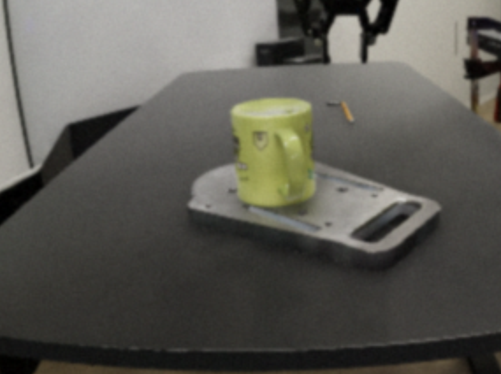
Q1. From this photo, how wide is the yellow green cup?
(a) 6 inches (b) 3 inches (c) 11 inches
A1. b

